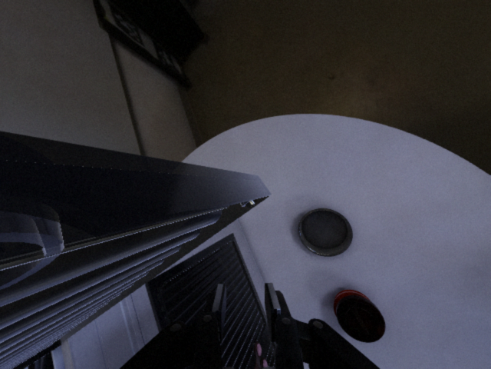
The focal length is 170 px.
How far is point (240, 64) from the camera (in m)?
1.216
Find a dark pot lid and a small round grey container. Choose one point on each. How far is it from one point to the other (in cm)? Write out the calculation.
Dark pot lid: at (358, 310), depth ≈ 28.3 cm
Small round grey container: at (334, 227), depth ≈ 32.7 cm
Offset in the image plane ≈ 12.8 cm
Depth offset = 32.7 - 28.3 = 4.4 cm
Total distance = √(offset in the image plane² + depth offset²) = √(12.8² + 4.4²) = 13.5 cm
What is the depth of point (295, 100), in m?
1.064
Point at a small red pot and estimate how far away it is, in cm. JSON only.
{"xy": [341, 295], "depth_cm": 30.2}
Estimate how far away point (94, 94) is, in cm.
69.2
